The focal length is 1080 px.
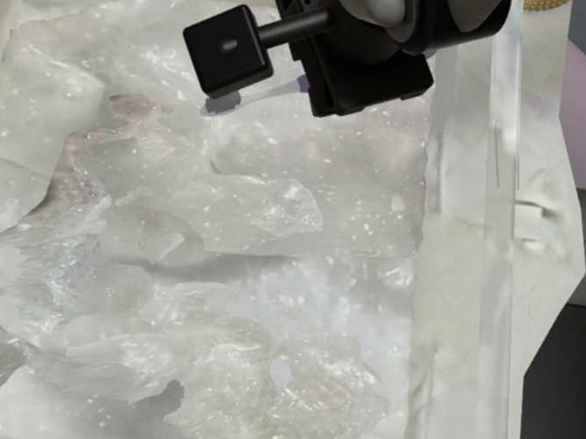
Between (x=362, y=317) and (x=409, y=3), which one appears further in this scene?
(x=362, y=317)

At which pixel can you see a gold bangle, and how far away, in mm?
[546,2], 851 mm

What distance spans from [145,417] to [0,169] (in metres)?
0.194

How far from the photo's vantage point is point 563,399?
95.4 cm

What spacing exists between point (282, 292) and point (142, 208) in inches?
4.27

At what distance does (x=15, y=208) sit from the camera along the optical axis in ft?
2.304

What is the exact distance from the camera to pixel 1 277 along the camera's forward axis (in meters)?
0.672

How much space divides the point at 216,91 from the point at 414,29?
131 millimetres

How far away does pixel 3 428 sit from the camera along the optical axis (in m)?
0.610

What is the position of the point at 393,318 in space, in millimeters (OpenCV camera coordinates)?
(65, 64, 707)

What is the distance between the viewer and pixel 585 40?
1339 millimetres

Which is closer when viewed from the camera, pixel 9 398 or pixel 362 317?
pixel 9 398

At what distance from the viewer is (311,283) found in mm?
711

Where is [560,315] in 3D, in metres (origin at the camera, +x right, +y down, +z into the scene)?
(0.240, 0.087, 0.987)

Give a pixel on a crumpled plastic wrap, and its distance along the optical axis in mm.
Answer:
(185, 247), 706 mm

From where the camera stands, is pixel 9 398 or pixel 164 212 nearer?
pixel 9 398

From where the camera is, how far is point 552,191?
2.611ft

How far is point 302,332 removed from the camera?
2.278 ft

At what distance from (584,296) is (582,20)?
0.449 meters
